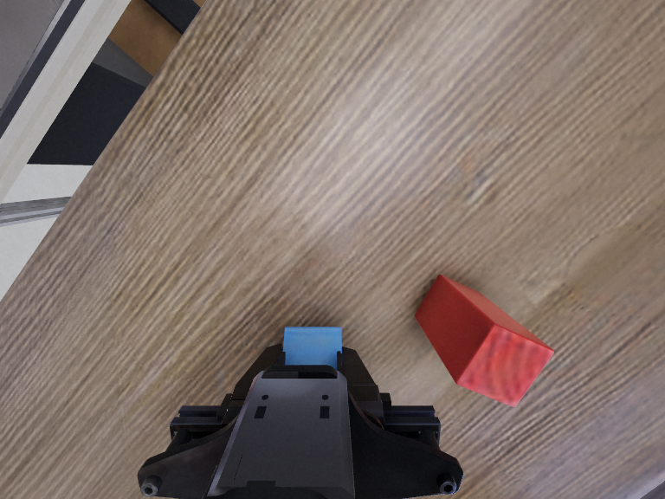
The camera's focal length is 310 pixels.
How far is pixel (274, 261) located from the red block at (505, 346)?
11.4 centimetres
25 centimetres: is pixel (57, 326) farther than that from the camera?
no
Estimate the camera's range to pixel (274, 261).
16.7 centimetres
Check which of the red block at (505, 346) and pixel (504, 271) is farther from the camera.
pixel (504, 271)
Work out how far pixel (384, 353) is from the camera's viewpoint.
18.4 centimetres
